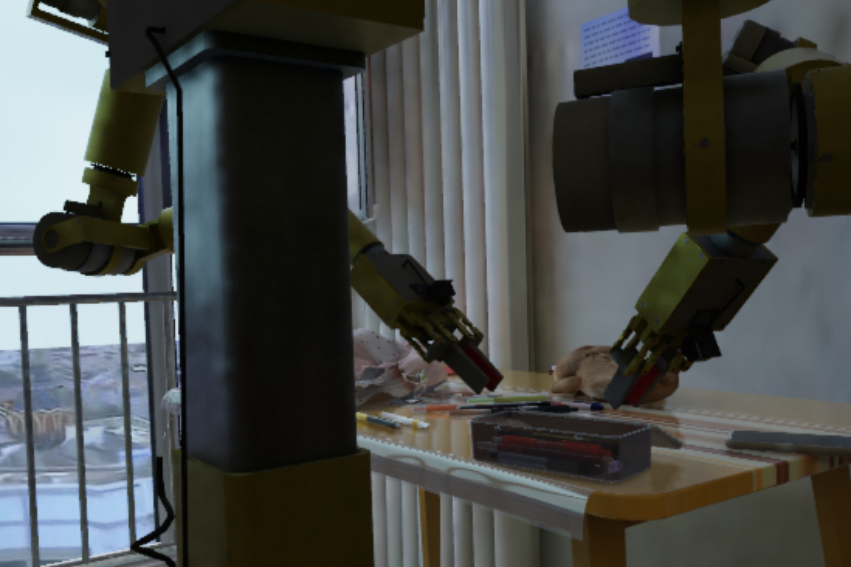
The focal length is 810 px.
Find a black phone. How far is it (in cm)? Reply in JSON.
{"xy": [757, 437], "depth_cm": 95.4}
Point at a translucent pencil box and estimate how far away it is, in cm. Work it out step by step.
Location: (561, 446)
Opposite edges: (471, 436), (650, 454)
Apparent span = √((650 − 471)² + (454 − 436)²) = 180 px
Actual span ≈ 19.2 cm
Depth = focal length × actual span / apparent span = 810 × 19.2 / 180 = 86.4 cm
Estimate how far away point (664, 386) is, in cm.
125.8
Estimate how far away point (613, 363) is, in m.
1.351
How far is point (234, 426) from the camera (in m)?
0.663
